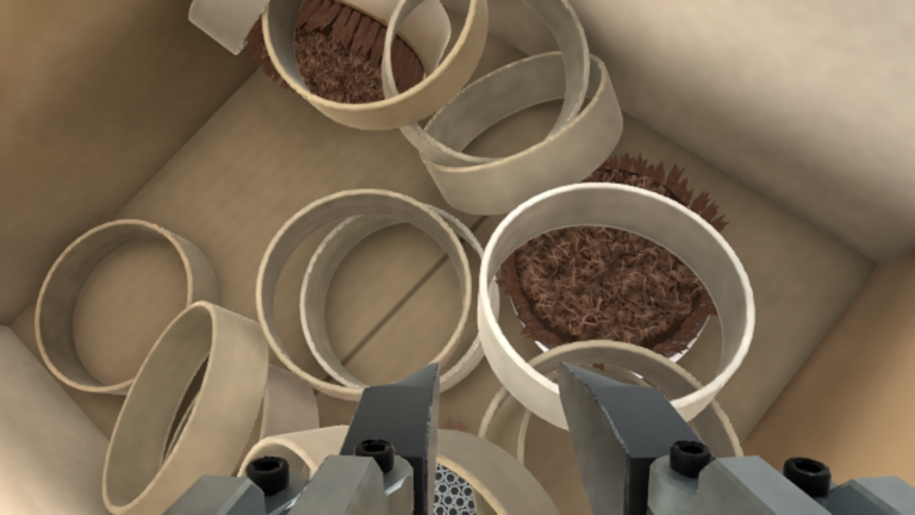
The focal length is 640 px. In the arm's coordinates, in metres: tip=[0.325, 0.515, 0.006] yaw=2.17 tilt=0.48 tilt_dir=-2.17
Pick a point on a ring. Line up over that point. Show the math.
Ring: at (655, 365)
Spot straight below the gripper: (522, 392)
Gap right in the image ≈ 0.045 m
Gap up in the image ≈ 0.011 m
Image right, in the arm's axes = (cos(yaw), sin(yaw)) = (cos(2.17), sin(2.17)) = (-0.564, 0.826)
Image up, in the arm's axes = (-sin(yaw), cos(yaw)) = (-0.826, -0.564)
Move = gap right × image right + gap up × image up = 0.045 × (-0.564, 0.826) + 0.011 × (-0.826, -0.564) = (-0.034, 0.031) m
New position = tip + move = (0.325, 0.515) + (-0.034, 0.031) = (0.291, 0.546) m
Distance to move = √((-0.034)² + 0.031²) = 0.046 m
Lined up to begin with (within 0.02 m)? 0.046 ≥ 0.02, so no
